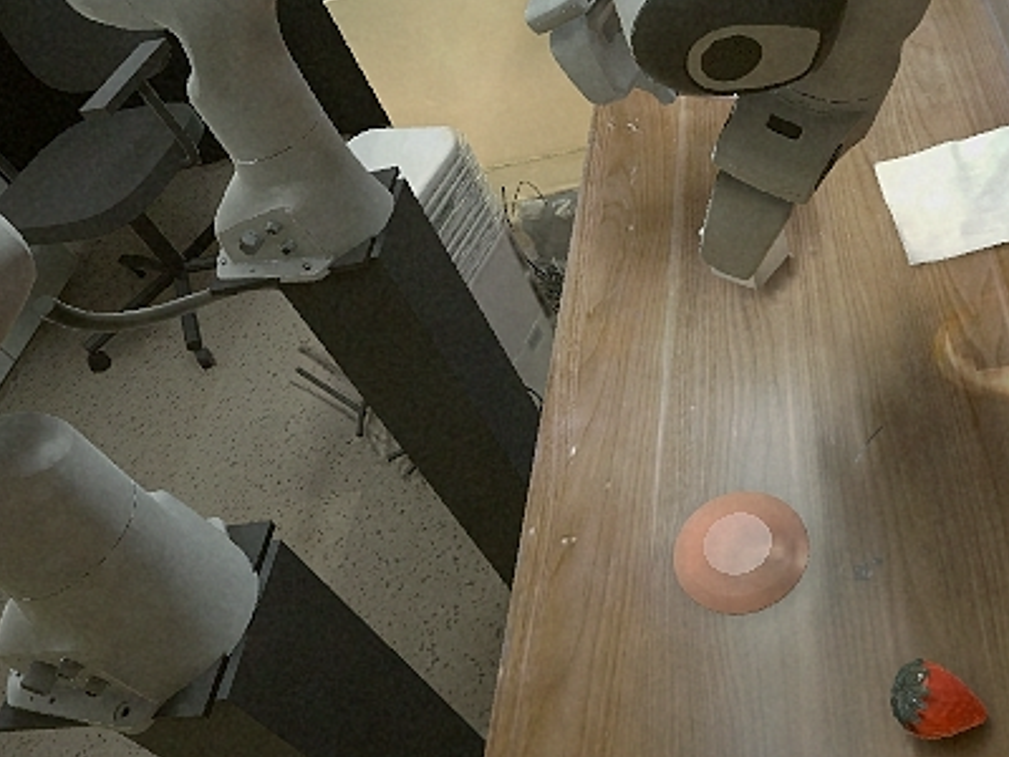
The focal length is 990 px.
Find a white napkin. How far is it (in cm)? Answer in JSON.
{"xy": [974, 215], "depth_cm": 86.8}
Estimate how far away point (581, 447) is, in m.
0.82
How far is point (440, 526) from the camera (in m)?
1.95
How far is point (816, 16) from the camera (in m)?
0.50
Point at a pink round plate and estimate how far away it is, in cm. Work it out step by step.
Location: (737, 563)
Edges: (674, 553), (809, 553)
Size in the image = 809 - 674 = 135 px
Actual size ~ 9.8 cm
Depth = focal length * actual size / size in the image = 990 * 9.8 / 135 = 71.9 cm
